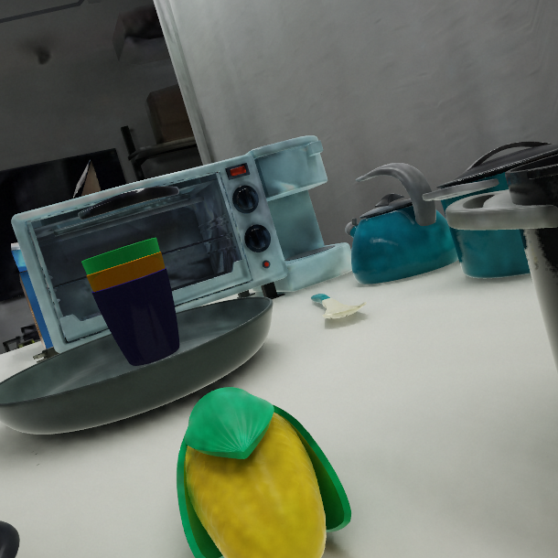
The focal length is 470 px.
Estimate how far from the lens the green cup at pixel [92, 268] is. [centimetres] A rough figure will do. ~42 cm.
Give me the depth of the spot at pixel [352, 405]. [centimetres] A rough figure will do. ~24 cm.
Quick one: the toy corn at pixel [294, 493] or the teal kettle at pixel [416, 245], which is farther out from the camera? The teal kettle.
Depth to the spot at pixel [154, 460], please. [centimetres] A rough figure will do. ~23 cm.
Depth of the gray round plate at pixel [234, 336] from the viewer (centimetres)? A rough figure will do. ~31 cm.
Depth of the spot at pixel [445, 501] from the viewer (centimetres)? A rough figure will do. ~15 cm.
